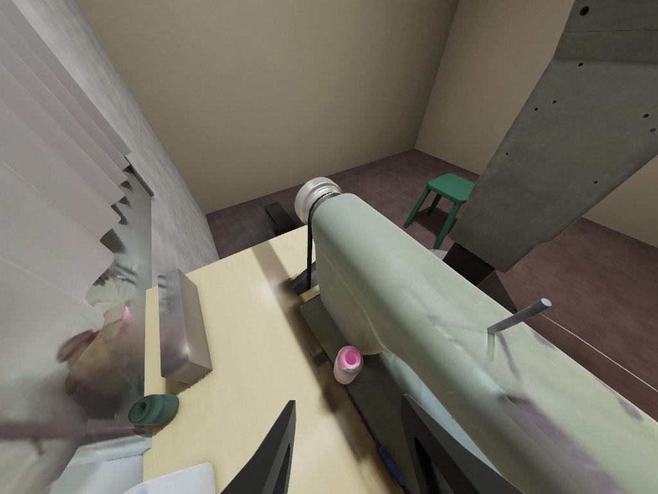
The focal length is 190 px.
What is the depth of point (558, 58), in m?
0.30
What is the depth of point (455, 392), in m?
0.14
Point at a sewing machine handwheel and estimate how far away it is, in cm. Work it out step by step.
Pixel: (314, 187)
Edges: (297, 215), (331, 180)
Apparent span = sqrt((331 - 297)^2 + (215 - 180)^2) = 49 px
Real span ≈ 7.6 cm
Depth = focal length * real span / apparent span = 190 * 7.6 / 49 = 29.5 cm
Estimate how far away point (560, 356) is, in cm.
13.1
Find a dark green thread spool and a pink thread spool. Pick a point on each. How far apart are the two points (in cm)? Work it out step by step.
Dark green thread spool: at (143, 408), depth ≈ 24.9 cm
Pink thread spool: at (349, 366), depth ≈ 21.9 cm
Gap across the image ≈ 27.6 cm
Depth gap = 24.9 - 21.9 = 3.0 cm
Straight-line distance = sqrt(gap across the image^2 + depth gap^2) = sqrt(27.6^2 + 3.0^2) = 27.8 cm
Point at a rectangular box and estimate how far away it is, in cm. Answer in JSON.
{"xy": [181, 366], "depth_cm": 26.0}
